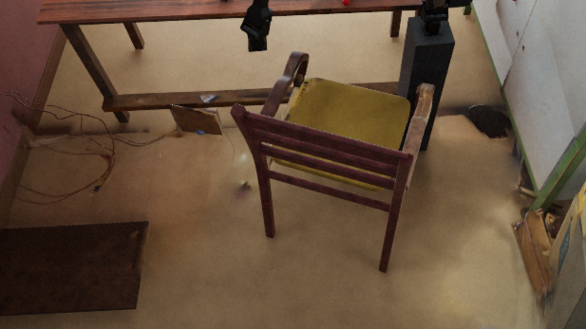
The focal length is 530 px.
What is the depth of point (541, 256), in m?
1.994
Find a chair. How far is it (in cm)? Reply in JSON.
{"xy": [325, 112], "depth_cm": 202.7}
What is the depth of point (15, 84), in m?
2.422
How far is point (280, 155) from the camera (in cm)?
172.4
